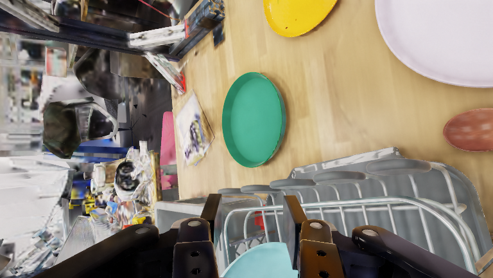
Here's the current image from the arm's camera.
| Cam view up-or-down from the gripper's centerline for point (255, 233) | down |
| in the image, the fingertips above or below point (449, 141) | below |
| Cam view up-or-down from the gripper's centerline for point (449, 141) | up |
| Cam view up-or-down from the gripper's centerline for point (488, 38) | up |
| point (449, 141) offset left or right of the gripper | 20.7cm to the right |
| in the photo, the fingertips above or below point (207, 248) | above |
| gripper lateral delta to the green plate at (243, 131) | 0.9cm to the left |
